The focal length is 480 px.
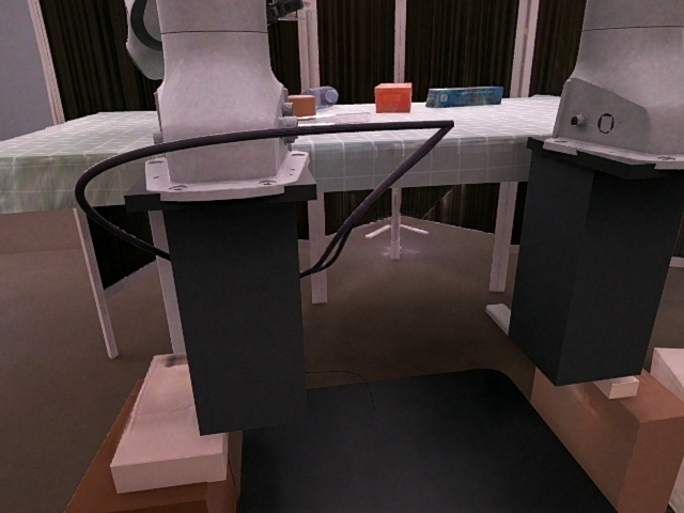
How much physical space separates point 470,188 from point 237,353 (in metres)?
1.40

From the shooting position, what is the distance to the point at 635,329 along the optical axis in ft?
2.23

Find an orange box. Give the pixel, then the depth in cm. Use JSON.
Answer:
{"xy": [398, 104], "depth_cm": 113.7}

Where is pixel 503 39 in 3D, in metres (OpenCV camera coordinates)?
(0.529, -0.709, 1.556)

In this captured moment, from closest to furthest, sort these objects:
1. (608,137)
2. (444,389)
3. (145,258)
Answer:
(608,137) < (444,389) < (145,258)

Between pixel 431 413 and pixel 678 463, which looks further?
pixel 431 413

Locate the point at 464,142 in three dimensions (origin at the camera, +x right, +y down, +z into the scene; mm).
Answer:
(198, -184, 771)

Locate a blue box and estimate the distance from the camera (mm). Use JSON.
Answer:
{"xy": [449, 102], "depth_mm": 1240}

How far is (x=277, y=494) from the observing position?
79.4 centimetres

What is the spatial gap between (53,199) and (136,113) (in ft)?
2.12

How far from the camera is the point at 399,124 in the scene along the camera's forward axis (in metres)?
0.43

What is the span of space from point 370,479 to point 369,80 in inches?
53.75

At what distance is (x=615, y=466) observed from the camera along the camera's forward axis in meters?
0.77

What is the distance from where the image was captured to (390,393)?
1027mm

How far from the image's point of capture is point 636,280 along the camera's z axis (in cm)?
64.6

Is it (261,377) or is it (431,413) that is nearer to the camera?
(261,377)

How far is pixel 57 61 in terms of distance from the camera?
1.19 m

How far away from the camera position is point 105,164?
380mm

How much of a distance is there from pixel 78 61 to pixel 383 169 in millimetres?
980
